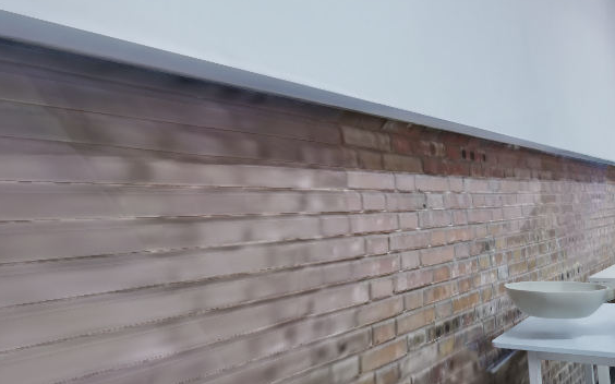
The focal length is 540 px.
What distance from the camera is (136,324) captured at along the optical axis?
0.904 meters

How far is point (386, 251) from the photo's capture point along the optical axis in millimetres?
1509

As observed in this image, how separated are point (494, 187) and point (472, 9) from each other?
0.741 metres

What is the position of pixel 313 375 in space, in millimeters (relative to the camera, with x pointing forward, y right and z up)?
(1223, 14, -420)

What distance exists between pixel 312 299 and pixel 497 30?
1310 millimetres

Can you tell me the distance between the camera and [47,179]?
811 millimetres

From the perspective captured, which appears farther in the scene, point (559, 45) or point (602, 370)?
point (602, 370)

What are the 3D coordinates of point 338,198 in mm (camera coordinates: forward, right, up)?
(1360, 79, -15)

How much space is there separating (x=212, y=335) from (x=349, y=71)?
0.628 meters

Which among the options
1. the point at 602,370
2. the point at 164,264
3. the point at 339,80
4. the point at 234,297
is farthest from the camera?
the point at 602,370

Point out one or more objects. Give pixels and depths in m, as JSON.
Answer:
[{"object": "cream pan", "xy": [538, 296], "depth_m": 1.591}]

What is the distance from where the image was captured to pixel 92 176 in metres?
0.865

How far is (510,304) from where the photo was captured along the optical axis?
2.197 metres

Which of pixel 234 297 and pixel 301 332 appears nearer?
pixel 234 297

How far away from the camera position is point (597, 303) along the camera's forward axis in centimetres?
158.6

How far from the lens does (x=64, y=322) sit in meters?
0.810

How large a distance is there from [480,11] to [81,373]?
1656 millimetres

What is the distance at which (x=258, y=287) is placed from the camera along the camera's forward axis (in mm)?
1120
